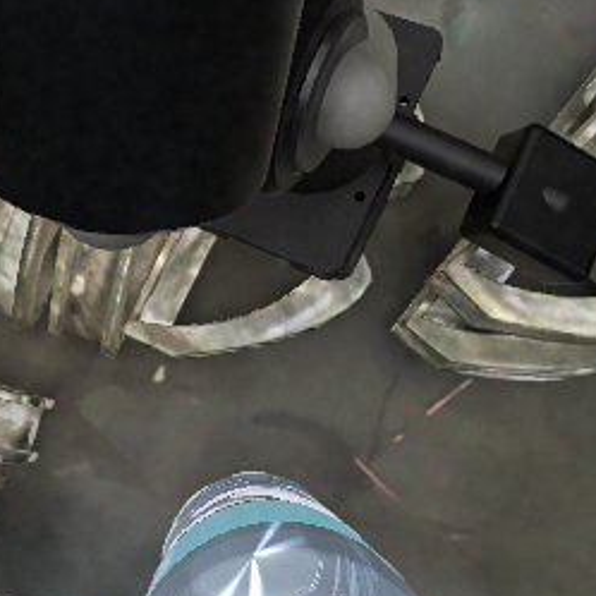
How far is the point at [484, 350] from where the picture was taken? Measure in cm.
35.3
Find the depth of the point at [396, 149]. Measure in cm.
28.4
depth from camera for the point at [68, 116]
Measure in cm.
13.1
Where along the depth axis is the point at [278, 247], counting from the camera? Measure in cm.
30.1
how far between the point at [467, 221] and the point at [396, 149]
Measure in cm.
3.5
